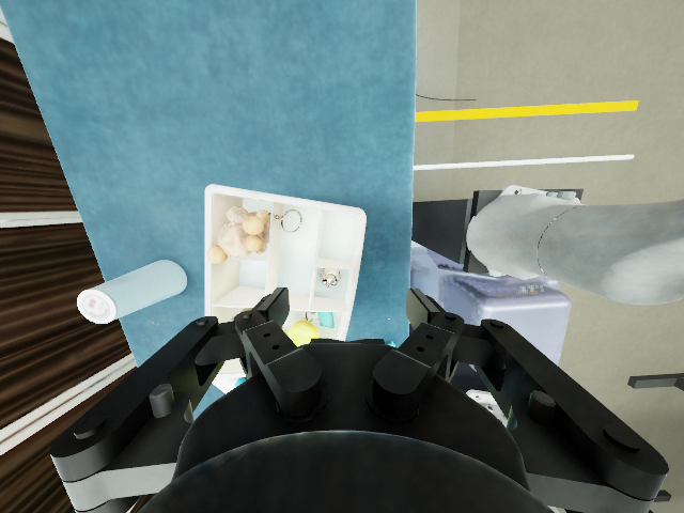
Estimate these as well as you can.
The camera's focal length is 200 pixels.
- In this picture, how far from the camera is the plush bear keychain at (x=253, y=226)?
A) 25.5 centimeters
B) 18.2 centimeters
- B
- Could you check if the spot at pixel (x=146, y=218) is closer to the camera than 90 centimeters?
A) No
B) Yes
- B
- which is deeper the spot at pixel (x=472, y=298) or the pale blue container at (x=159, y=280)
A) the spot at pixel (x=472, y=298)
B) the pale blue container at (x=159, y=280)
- A
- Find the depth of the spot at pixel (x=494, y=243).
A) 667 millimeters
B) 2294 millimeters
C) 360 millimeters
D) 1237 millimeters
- C
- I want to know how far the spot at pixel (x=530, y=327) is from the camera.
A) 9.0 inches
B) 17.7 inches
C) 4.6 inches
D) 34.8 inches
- B
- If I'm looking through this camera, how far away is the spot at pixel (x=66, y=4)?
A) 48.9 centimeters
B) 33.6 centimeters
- B
